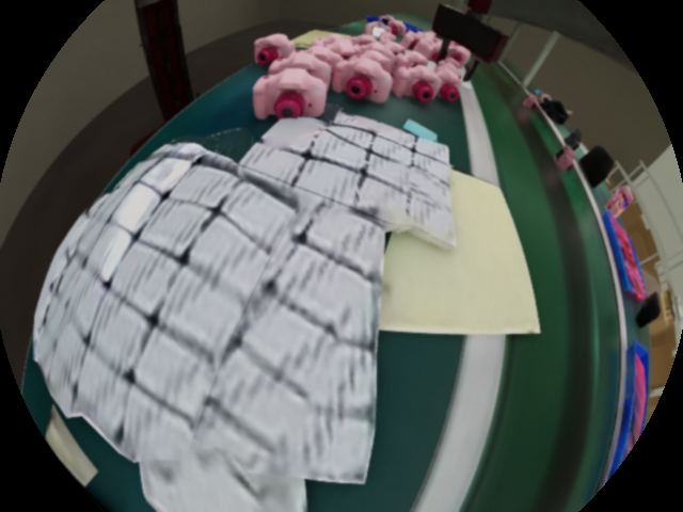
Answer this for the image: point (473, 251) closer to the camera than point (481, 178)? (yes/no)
yes
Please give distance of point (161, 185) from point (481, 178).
0.357 m
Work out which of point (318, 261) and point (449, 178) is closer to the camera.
point (318, 261)
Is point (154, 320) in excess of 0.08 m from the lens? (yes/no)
yes
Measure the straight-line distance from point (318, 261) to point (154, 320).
0.115 m
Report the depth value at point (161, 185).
0.154 m
